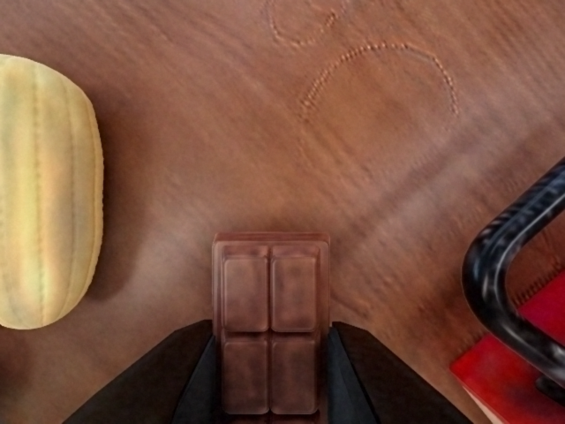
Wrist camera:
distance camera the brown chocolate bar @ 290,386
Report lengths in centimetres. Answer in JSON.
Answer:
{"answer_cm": 5.1}
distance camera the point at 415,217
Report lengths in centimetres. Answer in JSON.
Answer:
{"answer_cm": 9.2}
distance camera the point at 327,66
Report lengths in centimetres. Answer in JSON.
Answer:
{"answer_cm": 9.2}
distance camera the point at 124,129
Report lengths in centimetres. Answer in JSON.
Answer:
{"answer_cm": 9.0}
